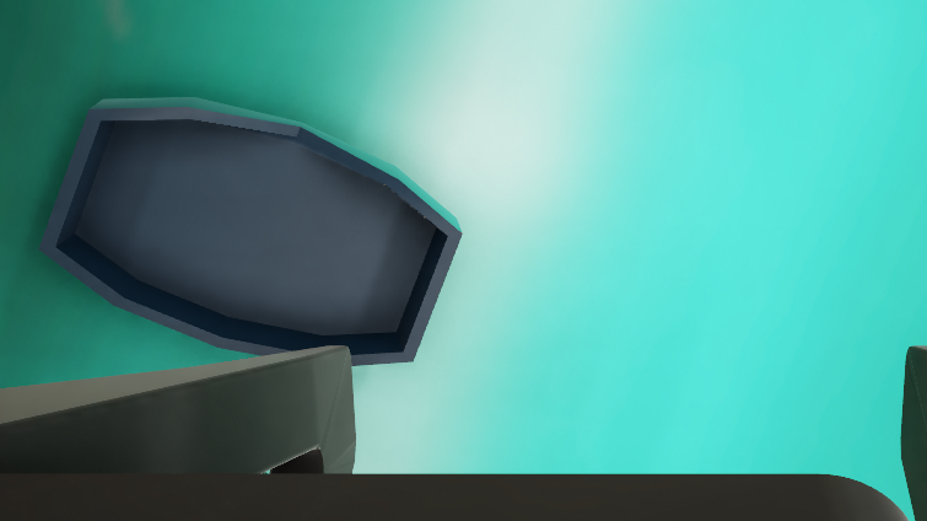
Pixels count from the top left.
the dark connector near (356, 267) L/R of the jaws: Left.
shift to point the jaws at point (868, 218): 4 cm right, 0 cm up.
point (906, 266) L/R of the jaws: Right.
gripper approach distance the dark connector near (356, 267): 3 cm.
